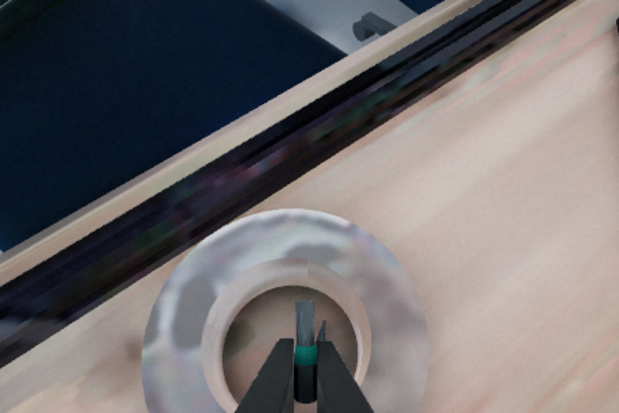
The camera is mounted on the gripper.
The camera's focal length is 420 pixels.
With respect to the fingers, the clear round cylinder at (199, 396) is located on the left.
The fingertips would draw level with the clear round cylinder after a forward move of 0.5 cm.
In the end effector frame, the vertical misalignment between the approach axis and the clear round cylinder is 2.1 cm down.
